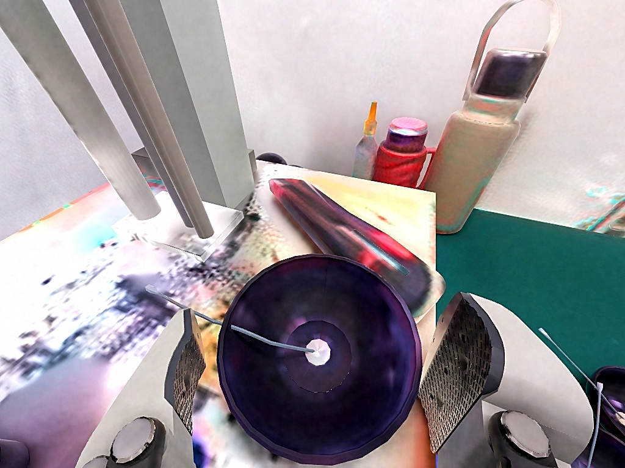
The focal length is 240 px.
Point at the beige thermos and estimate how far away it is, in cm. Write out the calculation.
Position in the image: (465, 172)
Opposite edges: (435, 151), (488, 183)
Size in pixels = sqrt((488 - 435)**2 + (183 - 151)**2) = 62 px
Actual size ~ 8.6 cm
Distance from the camera = focal length * actual size / size in pixels = 240 * 8.6 / 62 = 33.3 cm
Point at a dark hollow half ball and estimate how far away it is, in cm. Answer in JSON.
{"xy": [325, 312], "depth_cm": 12.7}
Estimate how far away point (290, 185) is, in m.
0.197
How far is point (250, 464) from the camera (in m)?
0.091
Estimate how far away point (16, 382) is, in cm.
11.0
